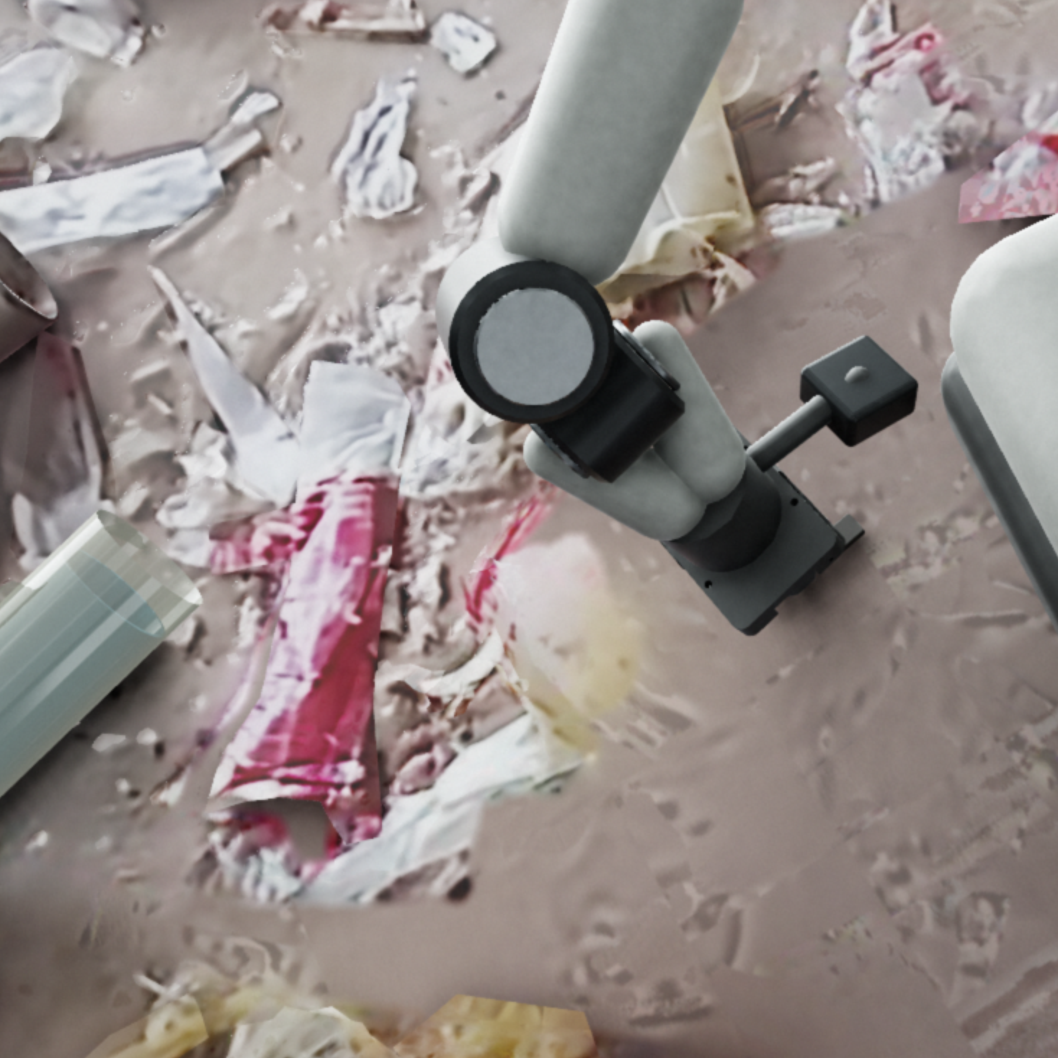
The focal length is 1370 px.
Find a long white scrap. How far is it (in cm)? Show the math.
Pixel: (33, 208)
Endpoints: (3, 234), (273, 140)
Size in the image = sqrt((273 - 3)^2 + (234 - 140)^2) = 286 px
Real size: about 21.0 cm
Distance from the camera = focal length * real size / size in the image = 1370 * 21.0 / 286 = 100.6 cm
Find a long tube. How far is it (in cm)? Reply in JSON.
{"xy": [67, 658], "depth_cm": 79.8}
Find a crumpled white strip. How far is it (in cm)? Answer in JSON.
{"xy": [381, 172], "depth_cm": 96.4}
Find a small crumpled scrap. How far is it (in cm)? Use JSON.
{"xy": [87, 19], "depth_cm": 111.1}
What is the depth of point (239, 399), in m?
0.934
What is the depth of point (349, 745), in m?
0.793
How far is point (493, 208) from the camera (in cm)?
88.8
